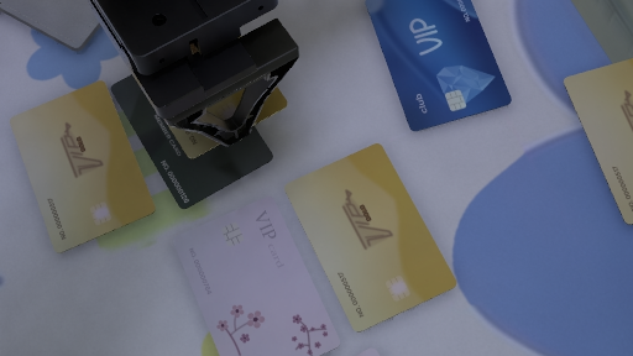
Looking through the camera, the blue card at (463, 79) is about 55.5 centimeters away.
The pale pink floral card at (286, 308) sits 51.1 centimeters from the camera.
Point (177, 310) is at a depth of 51.8 centimeters.
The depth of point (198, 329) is 51.3 centimeters.
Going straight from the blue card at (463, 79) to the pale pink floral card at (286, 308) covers 15.1 centimeters.
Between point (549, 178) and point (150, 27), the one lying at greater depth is point (549, 178).
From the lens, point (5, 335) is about 52.1 centimeters away.
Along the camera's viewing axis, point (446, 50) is 56.4 centimeters out.
